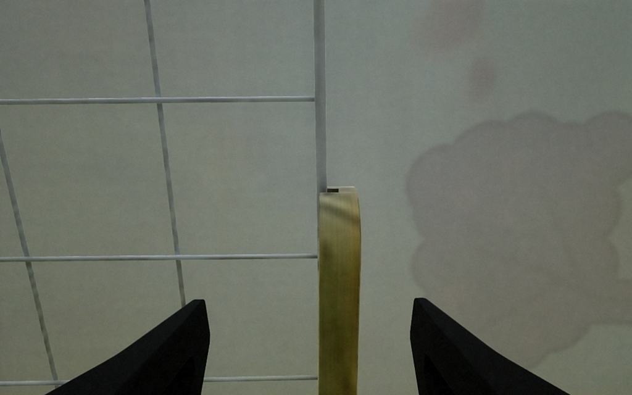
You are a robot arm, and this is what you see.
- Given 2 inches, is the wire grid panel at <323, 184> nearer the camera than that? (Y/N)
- N
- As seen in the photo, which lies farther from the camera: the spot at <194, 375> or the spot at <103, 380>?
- the spot at <194, 375>
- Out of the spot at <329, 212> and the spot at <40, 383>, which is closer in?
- the spot at <329, 212>
